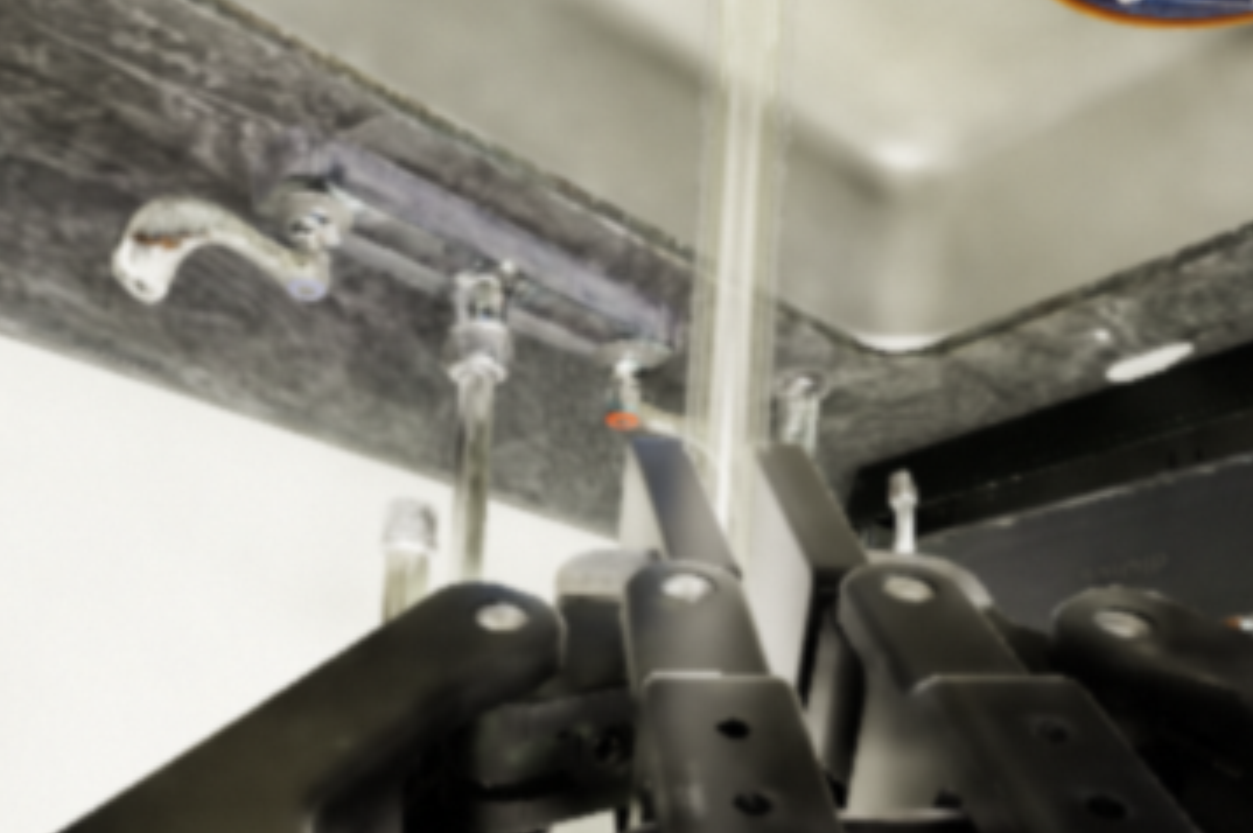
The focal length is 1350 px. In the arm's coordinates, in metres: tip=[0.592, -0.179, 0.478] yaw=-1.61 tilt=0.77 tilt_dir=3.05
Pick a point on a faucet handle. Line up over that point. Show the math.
Faucet handle: at (145, 267)
Where the gripper would land: above the picture
Error right in the picture ≈ -0.168 m
Error up in the picture ≈ -0.317 m
Picture right, in the arm's axes = (cos(yaw), sin(yaw)) = (cos(-1.61), sin(-1.61)) = (-0.039, -0.999)
Picture up, in the arm's axes = (-sin(yaw), cos(yaw)) = (0.999, -0.039)
Move = error right · picture right + error up · picture up = -0.168 · (-0.039, -0.999) + (-0.317) · (0.999, -0.039) = (-0.310, 0.180) m
Target = tip + move = (0.592, -0.179) + (-0.310, 0.180) = (0.282, 0.001) m
Length of the move = √((-0.310)² + 0.180²) = 0.358 m
Already lined up (within 0.02 m)? 0.358 ≥ 0.02, so no
